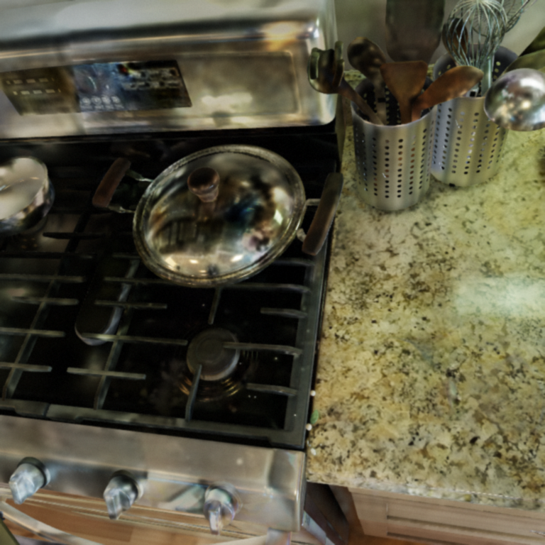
Question: Checking: how far is the pan lid at (200, 211) from my camera right now in cm?
Answer: 73 centimeters

Question: Assess if the surface at (299, 262) is at a larger distance from the camera than the silver ladle at (510, 111). Yes or no?
Answer: yes

Question: What is the depth value of the large pan at (317, 226) in cm?
Answer: 67 centimeters

Question: How far off is the utensil holder at (367, 139) from whoever took this picture in cm?
Answer: 71 centimeters

Question: Which one is closer up, the surface at (539, 47) or the stove grate at (12, 379)?
Answer: the surface at (539, 47)

Question: which is nearer, the surface at (130, 499) or the surface at (503, 231)
Answer: the surface at (130, 499)

